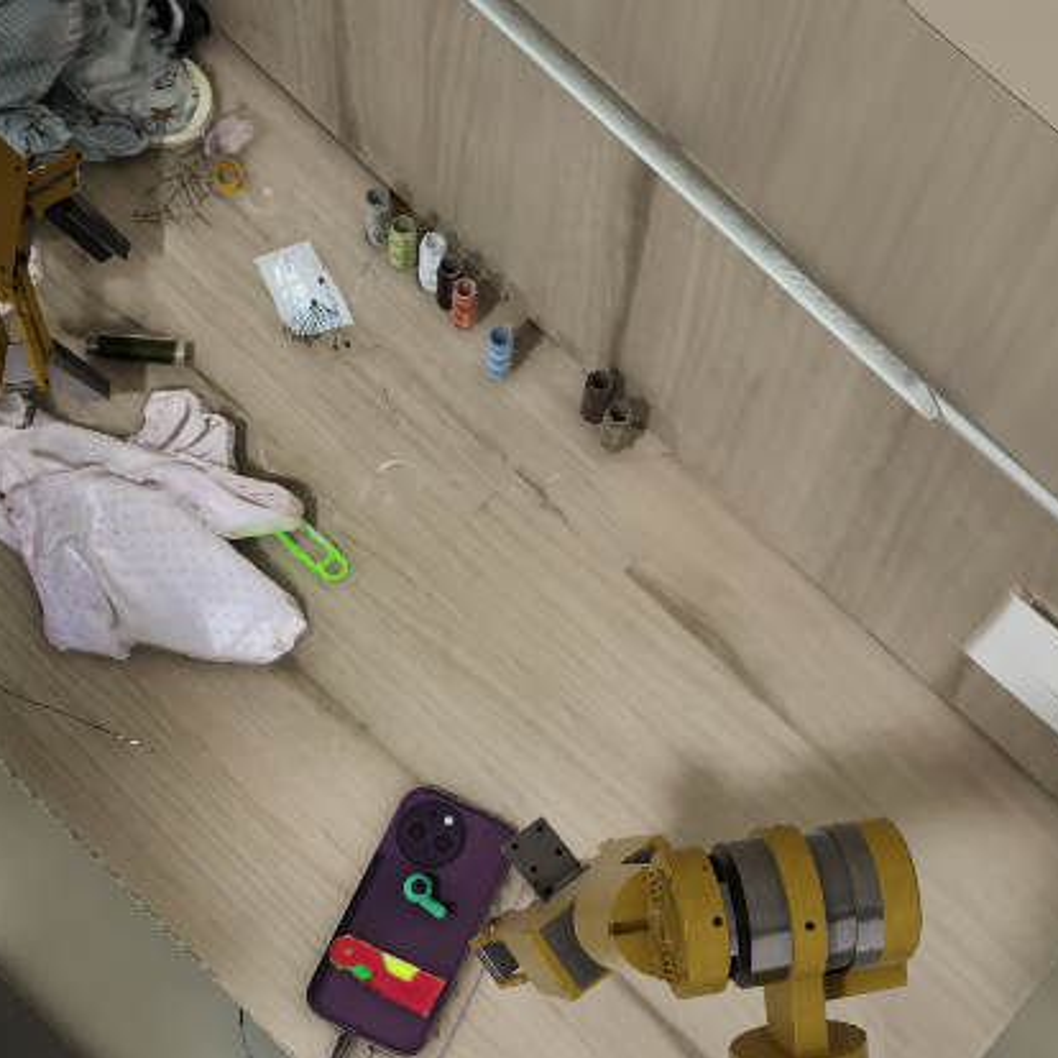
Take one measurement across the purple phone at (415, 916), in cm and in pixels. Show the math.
Real size: about 15.1 cm
Opposite edges: (357, 1034), (470, 807)
Apparent size = sqrt((470 - 357)^2 + (1034 - 807)^2) = 254 px
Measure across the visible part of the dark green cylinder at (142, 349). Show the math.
Real size: about 6.3 cm
Opposite edges: (87, 344), (186, 353)
Apparent size = sqrt((186 - 87)^2 + (353 - 344)^2) = 99 px
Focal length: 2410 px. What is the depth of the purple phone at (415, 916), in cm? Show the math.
Depth = focal length * real size / apparent size = 2410 * 15.1 / 254 = 143.3 cm
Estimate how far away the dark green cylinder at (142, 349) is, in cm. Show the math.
Depth = focal length * real size / apparent size = 2410 * 6.3 / 99 = 153.4 cm
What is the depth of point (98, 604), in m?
1.46
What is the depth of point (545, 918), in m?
1.16
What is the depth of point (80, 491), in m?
1.47
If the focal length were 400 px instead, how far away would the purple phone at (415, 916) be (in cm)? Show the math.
Depth = focal length * real size / apparent size = 400 * 15.1 / 254 = 23.8 cm
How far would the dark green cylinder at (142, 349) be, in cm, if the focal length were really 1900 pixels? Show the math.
Depth = focal length * real size / apparent size = 1900 * 6.3 / 99 = 120.9 cm
